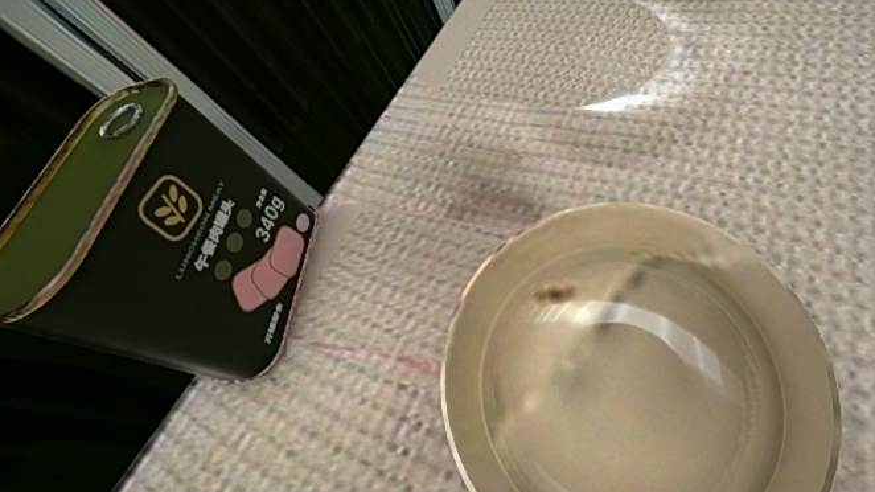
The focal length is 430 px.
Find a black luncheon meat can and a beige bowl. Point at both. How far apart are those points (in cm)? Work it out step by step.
Black luncheon meat can: at (200, 214), depth ≈ 19.8 cm
Beige bowl: at (623, 466), depth ≈ 16.0 cm
Offset in the image plane ≈ 20.5 cm
Depth offset = 19.8 − 16.0 = 3.8 cm
Total distance = √(offset in the image plane² + depth offset²) = √(20.5² + 3.8²) = 20.8 cm
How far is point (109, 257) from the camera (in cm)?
15.9
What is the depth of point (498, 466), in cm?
14.4
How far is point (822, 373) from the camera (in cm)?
12.2
